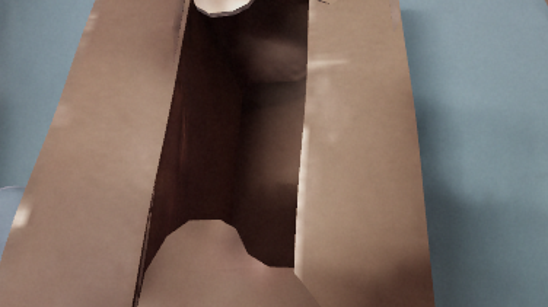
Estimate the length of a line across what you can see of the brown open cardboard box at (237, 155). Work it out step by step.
Physical size ≈ 16.4 cm
Edges: (36, 159), (419, 152)
Apparent size = √((419 - 36)² + (159 - 152)²) = 383 px
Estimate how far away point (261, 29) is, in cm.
30.9
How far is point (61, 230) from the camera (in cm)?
17.4
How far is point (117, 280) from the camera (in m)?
0.166
